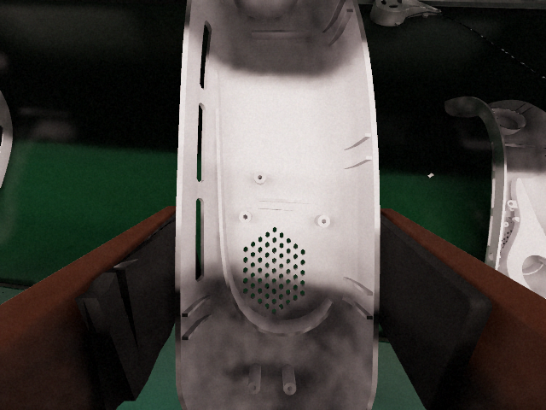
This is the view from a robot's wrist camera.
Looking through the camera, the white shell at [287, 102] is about 7 centimeters away.
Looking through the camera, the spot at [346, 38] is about 6 centimeters away.
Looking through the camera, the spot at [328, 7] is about 7 centimeters away.
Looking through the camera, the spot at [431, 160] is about 21 centimeters away.
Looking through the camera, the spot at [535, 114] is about 17 centimeters away.
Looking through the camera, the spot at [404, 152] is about 22 centimeters away.
